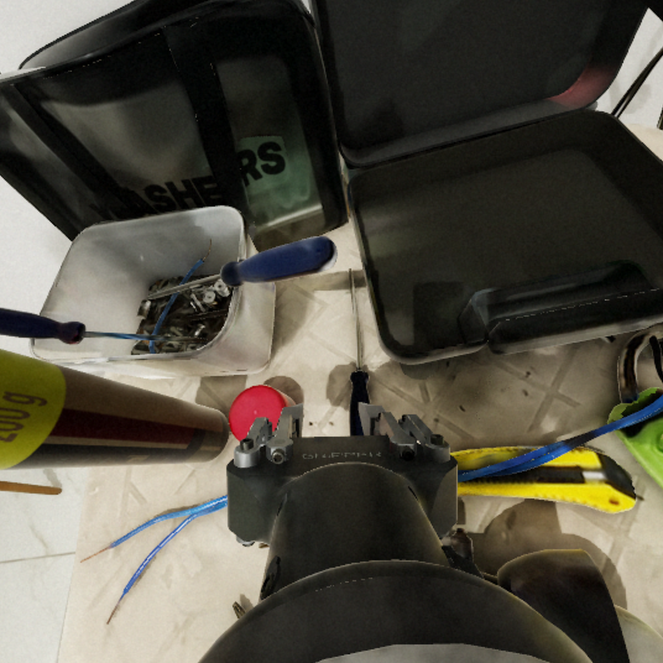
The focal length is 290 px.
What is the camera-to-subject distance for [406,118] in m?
0.35

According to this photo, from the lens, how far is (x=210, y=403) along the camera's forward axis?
310mm

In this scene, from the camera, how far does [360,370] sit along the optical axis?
0.936ft

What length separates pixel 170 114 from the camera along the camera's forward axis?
0.22 meters

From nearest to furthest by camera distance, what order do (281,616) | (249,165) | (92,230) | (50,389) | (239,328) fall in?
(281,616) → (50,389) → (239,328) → (249,165) → (92,230)

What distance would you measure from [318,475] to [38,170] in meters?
0.39

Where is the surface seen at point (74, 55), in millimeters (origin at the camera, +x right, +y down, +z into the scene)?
(-252, -272, 278)

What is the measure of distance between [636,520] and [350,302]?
294mm

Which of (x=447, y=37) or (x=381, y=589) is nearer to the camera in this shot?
(x=381, y=589)

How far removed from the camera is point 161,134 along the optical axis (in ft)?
0.75

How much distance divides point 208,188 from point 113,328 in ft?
0.59

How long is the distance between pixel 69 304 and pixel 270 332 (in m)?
0.19

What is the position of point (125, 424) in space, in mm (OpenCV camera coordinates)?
(-125, 57, 173)

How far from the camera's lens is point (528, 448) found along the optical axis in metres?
0.24

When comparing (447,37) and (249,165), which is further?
(447,37)

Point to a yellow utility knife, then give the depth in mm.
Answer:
(581, 480), 222 mm

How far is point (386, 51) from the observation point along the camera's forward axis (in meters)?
0.30

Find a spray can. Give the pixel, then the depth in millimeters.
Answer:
(20, 395), 122 millimeters

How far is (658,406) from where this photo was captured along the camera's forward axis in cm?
21.4
